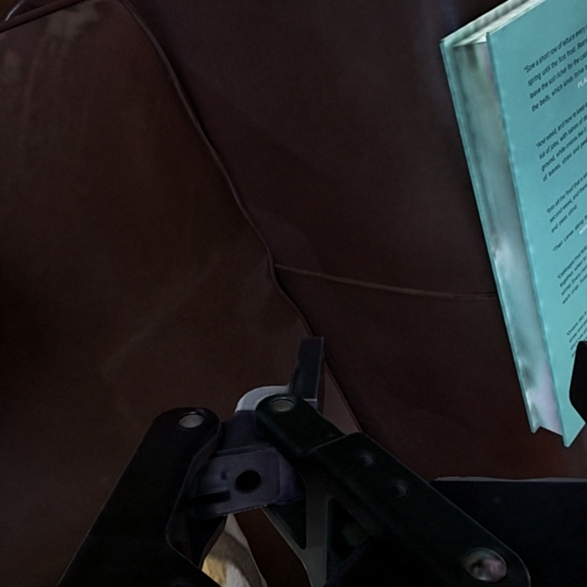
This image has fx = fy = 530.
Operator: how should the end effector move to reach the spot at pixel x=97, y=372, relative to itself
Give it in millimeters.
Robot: Move 180 millimeters to the left, 73 millimeters down and 127 millimeters forward.
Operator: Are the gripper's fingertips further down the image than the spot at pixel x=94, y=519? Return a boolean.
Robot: False.
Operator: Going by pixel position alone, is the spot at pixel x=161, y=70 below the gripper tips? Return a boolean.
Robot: False.
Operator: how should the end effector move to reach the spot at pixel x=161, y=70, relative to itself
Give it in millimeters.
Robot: Move 149 millimeters to the left, 96 millimeters up and 209 millimeters forward.
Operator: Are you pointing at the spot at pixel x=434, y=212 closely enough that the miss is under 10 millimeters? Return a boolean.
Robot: false
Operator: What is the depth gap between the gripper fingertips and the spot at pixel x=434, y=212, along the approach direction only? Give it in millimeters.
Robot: The spot at pixel x=434, y=212 is 138 millimeters ahead.
